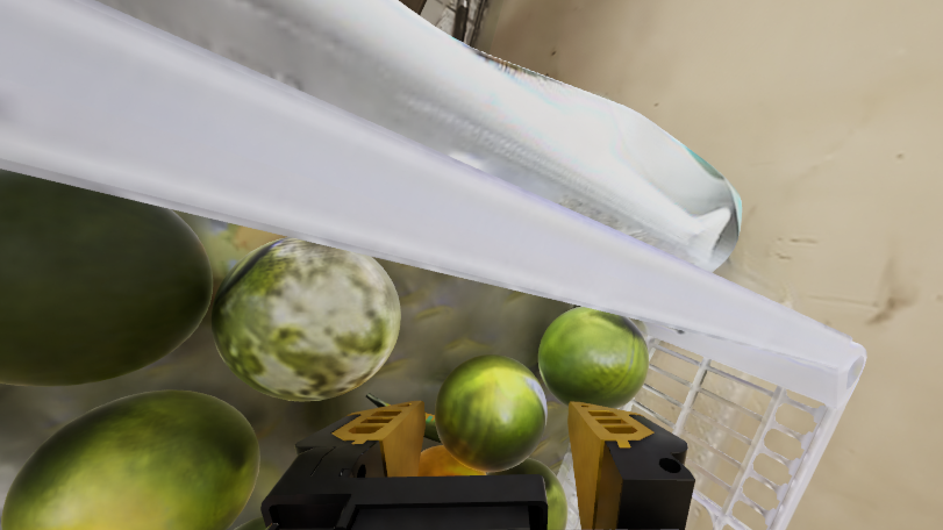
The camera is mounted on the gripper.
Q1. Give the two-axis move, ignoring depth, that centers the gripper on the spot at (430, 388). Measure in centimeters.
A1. Go 3.7 centimeters left and 0.1 centimeters up.

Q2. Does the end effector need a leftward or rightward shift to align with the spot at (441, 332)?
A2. Hmm, left.

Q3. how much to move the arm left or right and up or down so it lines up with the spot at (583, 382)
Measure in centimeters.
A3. Shift 4.4 centimeters right and 1.2 centimeters up.

